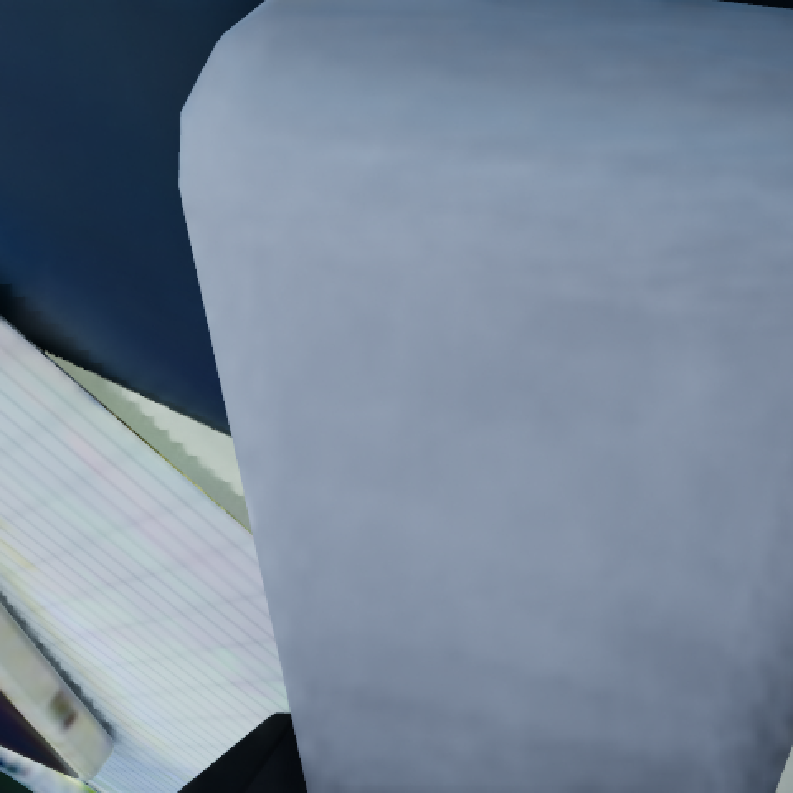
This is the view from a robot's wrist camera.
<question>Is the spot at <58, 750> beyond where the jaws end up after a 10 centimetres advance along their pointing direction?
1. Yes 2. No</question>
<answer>2.</answer>
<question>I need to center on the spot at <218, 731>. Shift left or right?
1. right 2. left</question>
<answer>2.</answer>
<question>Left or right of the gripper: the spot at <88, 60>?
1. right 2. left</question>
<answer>2.</answer>
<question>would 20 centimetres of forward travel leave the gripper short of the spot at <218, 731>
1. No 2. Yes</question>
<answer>1.</answer>
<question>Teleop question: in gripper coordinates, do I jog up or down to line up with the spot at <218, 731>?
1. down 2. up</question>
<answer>1.</answer>
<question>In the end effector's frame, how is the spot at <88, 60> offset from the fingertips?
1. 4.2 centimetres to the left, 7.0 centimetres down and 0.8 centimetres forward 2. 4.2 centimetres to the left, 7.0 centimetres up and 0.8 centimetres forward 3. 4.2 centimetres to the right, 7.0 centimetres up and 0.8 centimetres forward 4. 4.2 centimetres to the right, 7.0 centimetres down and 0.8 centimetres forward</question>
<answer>2.</answer>
